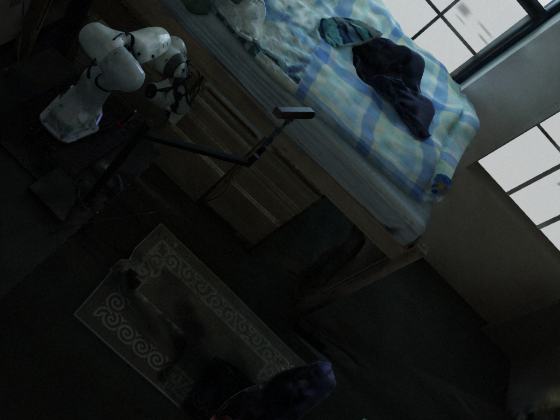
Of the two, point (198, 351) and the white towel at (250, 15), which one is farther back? Point (198, 351)
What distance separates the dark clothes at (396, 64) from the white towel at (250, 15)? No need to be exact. 0.9m
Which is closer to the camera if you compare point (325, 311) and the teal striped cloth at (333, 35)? The teal striped cloth at (333, 35)
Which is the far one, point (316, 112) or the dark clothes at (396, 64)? The dark clothes at (396, 64)
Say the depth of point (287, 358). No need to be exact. 3.1m
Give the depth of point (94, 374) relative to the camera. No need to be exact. 2.4m
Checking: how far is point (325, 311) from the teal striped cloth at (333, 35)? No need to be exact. 1.7m
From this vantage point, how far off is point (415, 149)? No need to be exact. 2.7m
